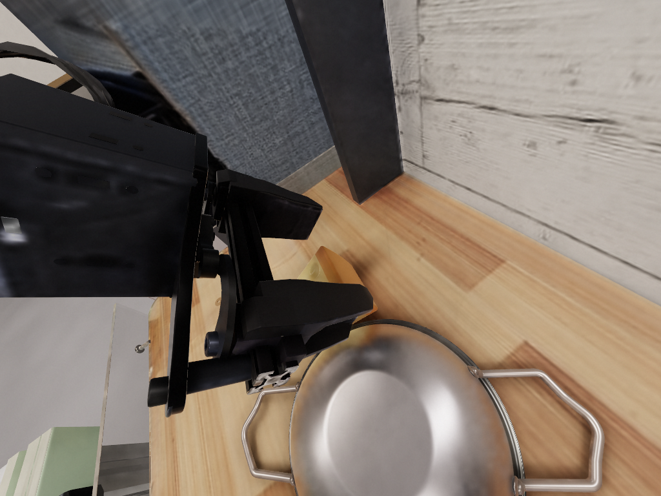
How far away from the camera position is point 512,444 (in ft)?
0.291

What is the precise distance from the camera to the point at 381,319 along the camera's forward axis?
0.131 m

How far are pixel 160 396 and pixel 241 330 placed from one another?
0.019 m

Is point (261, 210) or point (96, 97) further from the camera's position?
point (261, 210)

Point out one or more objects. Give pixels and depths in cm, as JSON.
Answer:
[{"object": "silver metal pan", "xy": [357, 441], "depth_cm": 8.2}]

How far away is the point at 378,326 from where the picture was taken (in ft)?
0.379

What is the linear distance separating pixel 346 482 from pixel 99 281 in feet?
0.316

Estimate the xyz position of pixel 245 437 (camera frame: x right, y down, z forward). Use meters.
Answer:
(-0.043, 0.095, 0.118)

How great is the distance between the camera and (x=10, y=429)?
0.881 m

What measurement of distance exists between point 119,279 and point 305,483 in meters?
0.093

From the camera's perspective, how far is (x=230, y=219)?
97mm

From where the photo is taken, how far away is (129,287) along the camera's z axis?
0.067 meters

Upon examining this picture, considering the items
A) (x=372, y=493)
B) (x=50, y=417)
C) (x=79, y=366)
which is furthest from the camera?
(x=79, y=366)

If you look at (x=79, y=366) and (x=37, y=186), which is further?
(x=79, y=366)

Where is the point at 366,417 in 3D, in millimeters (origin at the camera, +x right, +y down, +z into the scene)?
(13, 61, 85)

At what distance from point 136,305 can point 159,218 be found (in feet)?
4.319

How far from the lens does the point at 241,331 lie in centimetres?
5.7

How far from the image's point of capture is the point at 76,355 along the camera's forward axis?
99.3cm
